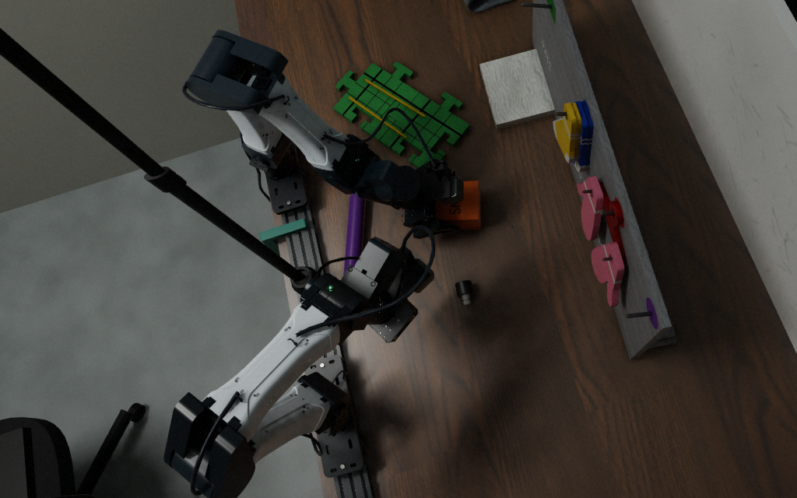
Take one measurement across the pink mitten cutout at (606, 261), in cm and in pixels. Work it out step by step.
True span ≈ 7.2 cm
Edge pixels: (602, 245), (615, 290)
Span in the image = √((615 − 602)² + (290 − 245)²) = 47 px
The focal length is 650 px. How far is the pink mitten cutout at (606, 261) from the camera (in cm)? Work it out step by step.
Depth = focal length × true span / span in the image = 650 × 7.2 / 47 = 99.6 cm
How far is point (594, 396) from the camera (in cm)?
109.8
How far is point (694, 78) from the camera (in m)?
1.13
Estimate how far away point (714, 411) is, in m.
1.06
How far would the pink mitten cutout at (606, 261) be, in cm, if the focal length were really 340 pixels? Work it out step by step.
Depth = focal length × true span / span in the image = 340 × 7.2 / 47 = 52.1 cm
